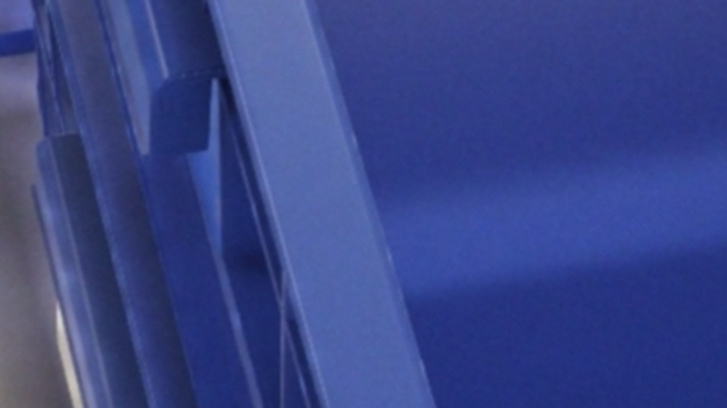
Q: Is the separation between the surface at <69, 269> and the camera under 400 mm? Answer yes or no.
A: no
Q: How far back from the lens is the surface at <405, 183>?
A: 733 mm, roughly.
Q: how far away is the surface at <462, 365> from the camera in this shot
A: Roughly 710 mm.
